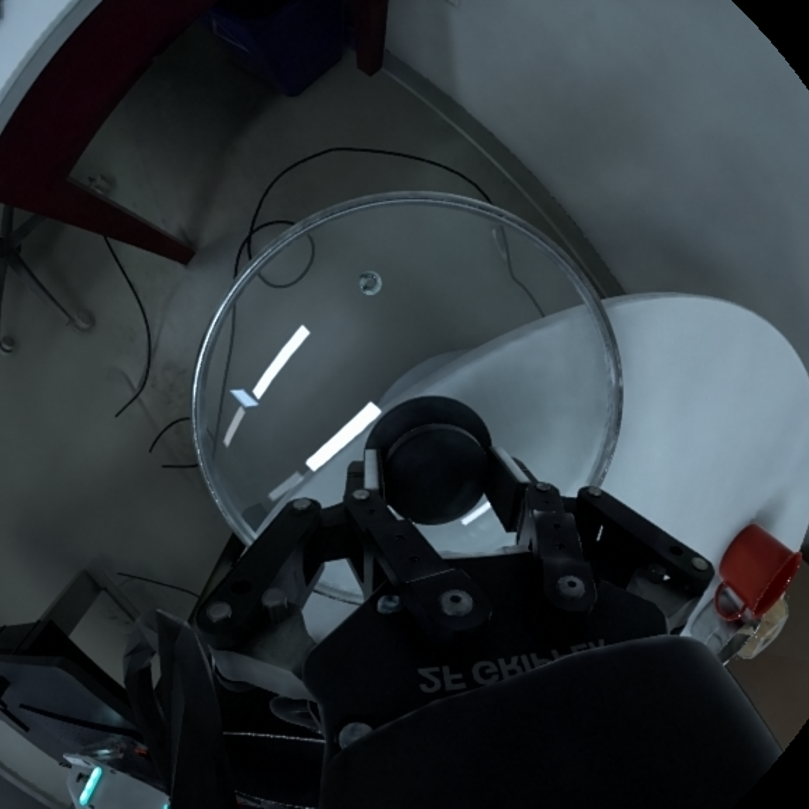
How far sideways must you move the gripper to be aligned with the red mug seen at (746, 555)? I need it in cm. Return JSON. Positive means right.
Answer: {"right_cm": 39.0}
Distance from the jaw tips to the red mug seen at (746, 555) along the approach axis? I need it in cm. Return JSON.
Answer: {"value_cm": 2.8}
